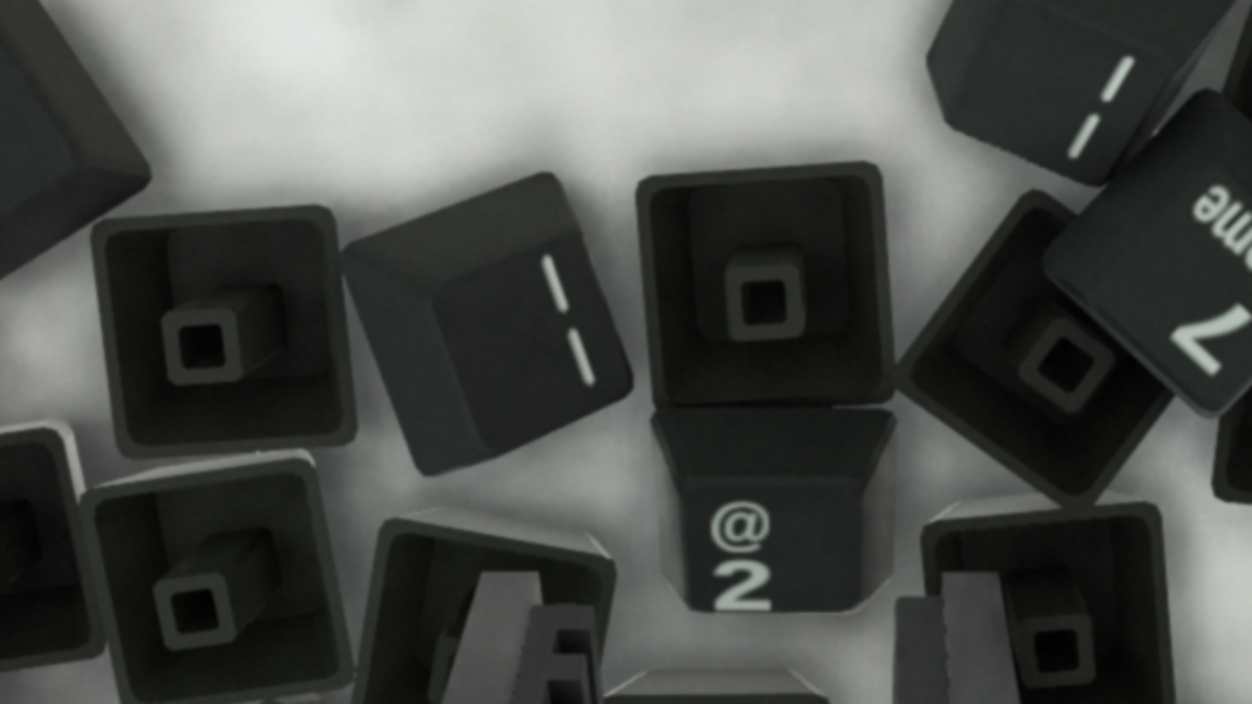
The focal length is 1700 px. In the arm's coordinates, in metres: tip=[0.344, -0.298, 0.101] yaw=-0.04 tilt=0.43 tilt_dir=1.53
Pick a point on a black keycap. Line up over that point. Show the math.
Black keycap: pixel (807, 479)
Going straight down, the gripper lands at: (754, 569)
Gap right in the picture ≈ 0.004 m
Gap up in the picture ≈ 0.008 m
Picture right, in the arm's axes = (cos(yaw), sin(yaw)) = (cos(-0.04), sin(-0.04)) = (0.999, -0.040)
Picture up, in the arm's axes = (-sin(yaw), cos(yaw)) = (0.040, 0.999)
Move = gap right * picture right + gap up * picture up = 0.004 * (0.999, -0.040) + 0.008 * (0.040, 0.999) = (0.004, 0.008) m
Goal = tip + move = (0.344, -0.298) + (0.004, 0.008) = (0.348, -0.290) m
Distance to move = sqrt(0.004^2 + 0.008^2) = 0.009 m
Already lined up (within 0.02 m)? 0.009 < 0.02, so yes
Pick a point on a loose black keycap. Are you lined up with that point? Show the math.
Loose black keycap: pixel (183, 298)
Going straight down, the gripper lands at: (754, 569)
Gap right in the picture ≈ -0.046 m
Gap up in the picture ≈ 0.018 m
Picture right, in the arm's axes = (cos(yaw), sin(yaw)) = (cos(-0.04), sin(-0.04)) = (0.999, -0.040)
Picture up, in the arm's axes = (-sin(yaw), cos(yaw)) = (0.040, 0.999)
Move = gap right * picture right + gap up * picture up = -0.046 * (0.999, -0.040) + 0.018 * (0.040, 0.999) = (-0.045, 0.020) m
Goal = tip + move = (0.344, -0.298) + (-0.045, 0.020) = (0.299, -0.278) m
Distance to move = sqrt((-0.045)^2 + 0.020^2) = 0.049 m
Lined up (within 0.02 m)? 0.049 >= 0.02, so no
